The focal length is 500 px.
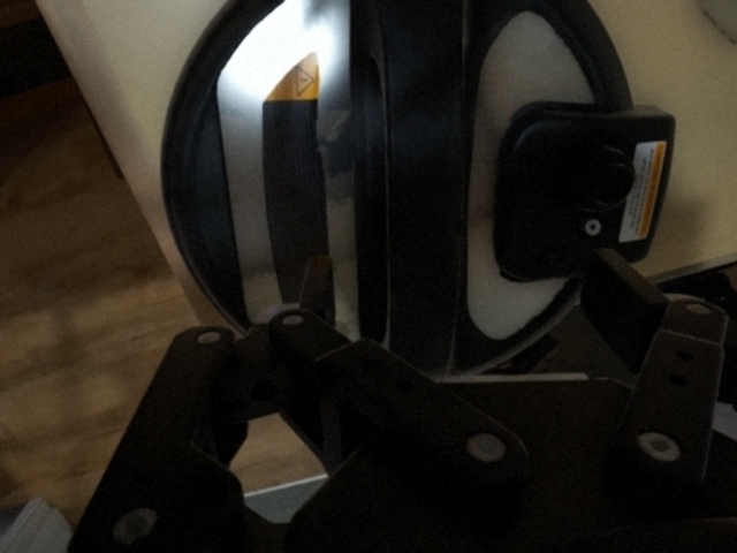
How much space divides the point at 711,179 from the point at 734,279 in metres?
1.107

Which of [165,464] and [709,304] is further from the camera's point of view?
[709,304]

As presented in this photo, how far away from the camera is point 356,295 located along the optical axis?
0.928 ft

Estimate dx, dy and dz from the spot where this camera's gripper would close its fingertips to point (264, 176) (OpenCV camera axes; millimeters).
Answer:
(-82, -47, 80)

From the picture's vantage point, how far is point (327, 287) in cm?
13.8

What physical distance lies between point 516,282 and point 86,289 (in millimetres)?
1158

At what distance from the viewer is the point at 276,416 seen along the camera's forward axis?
4.386ft

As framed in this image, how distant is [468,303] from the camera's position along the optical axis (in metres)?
0.290

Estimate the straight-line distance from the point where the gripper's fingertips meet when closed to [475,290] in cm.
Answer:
11.8

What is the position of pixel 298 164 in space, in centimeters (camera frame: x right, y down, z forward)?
(-3.5, -5.6, 25.1)

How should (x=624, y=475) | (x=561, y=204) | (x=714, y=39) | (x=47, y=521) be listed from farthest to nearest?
(x=47, y=521)
(x=714, y=39)
(x=561, y=204)
(x=624, y=475)

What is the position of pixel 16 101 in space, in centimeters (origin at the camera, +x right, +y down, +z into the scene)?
(-70.3, -34.8, 100.6)

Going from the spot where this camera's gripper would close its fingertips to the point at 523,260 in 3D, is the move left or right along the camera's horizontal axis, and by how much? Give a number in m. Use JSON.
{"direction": "right", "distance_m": 0.053}

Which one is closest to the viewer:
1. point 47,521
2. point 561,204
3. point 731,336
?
point 731,336

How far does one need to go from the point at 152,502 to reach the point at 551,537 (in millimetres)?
56

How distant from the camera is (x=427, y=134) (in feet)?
0.662

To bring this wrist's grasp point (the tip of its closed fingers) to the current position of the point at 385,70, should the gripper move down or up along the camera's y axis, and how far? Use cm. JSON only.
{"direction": "up", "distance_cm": 7.9}

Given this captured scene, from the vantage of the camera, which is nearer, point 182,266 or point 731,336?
point 731,336

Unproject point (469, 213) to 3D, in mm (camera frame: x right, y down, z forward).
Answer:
(53, -33, 266)

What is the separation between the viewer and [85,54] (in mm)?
278

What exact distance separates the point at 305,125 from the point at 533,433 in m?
0.196

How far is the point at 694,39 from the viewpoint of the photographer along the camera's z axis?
0.921 ft

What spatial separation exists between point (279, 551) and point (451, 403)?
3.4cm

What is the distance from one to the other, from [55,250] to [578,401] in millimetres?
1282

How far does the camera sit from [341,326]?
0.292 metres

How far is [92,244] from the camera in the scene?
3.712ft
